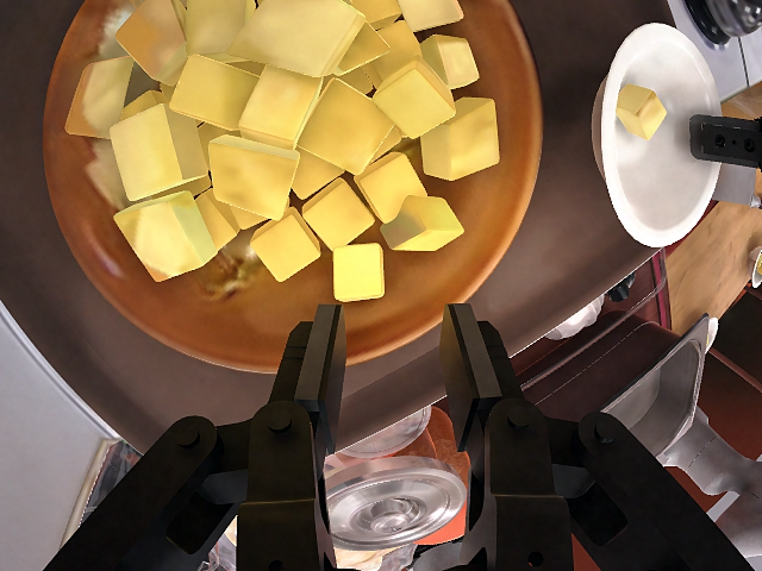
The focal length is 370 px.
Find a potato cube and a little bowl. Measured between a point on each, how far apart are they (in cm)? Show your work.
Potato cube: pixel (350, 268), depth: about 13.2 cm
Little bowl: pixel (639, 173), depth: about 14.1 cm
Difference across the image: about 14.6 cm
Depth difference = 14.1 - 13.2 = 0.9 cm
Total distance = sqrt(difference across the image^2 + depth difference^2) = sqrt(14.6^2 + 0.9^2) = 14.6 cm
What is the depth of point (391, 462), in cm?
24.7
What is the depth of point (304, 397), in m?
0.073
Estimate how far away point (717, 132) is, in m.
0.104
